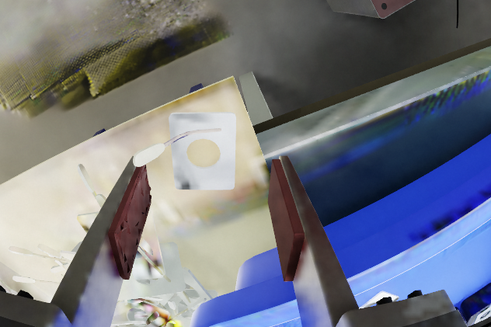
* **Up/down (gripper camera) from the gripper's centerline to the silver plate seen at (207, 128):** up
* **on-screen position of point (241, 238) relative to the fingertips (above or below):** below
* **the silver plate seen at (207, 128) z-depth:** 130 millimeters
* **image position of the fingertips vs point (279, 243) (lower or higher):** higher
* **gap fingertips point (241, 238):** 59 millimeters
